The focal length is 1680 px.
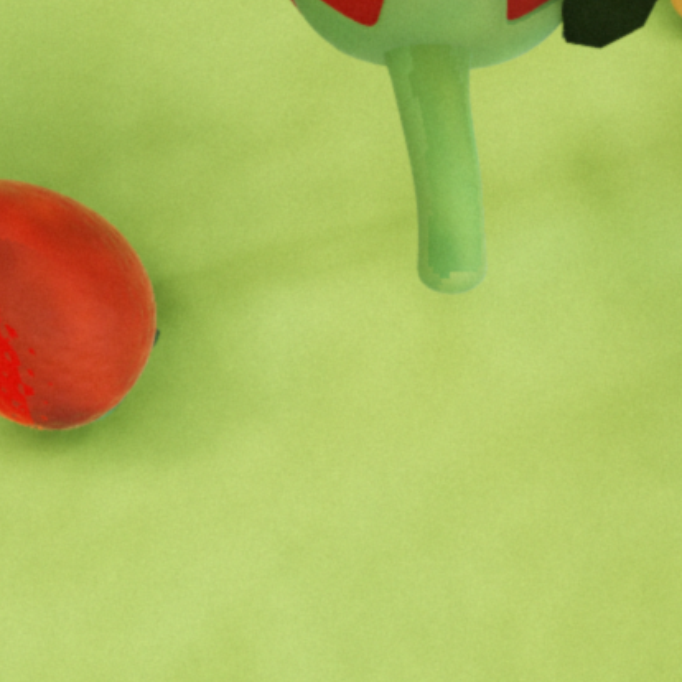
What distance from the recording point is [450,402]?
0.295 meters

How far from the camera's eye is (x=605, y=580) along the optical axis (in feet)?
0.925

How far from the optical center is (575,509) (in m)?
0.286

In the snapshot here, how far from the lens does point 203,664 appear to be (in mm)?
277

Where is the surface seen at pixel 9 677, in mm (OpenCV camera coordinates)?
(-55, 55, 277)

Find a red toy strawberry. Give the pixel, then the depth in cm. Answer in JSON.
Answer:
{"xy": [71, 298], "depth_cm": 26.4}

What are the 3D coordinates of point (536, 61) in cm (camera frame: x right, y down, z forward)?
(3.7, -5.4, 32.2)

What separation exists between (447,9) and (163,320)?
0.095 meters

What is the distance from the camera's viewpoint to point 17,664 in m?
0.277

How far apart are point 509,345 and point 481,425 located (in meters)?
0.016

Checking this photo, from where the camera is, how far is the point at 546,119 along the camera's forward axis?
12.51 inches

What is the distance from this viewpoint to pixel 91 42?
328 mm

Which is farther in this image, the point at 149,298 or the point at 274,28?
the point at 274,28

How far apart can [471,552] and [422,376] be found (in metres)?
0.033

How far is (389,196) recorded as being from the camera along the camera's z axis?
0.311 meters

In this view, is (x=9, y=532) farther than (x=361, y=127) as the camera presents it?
No
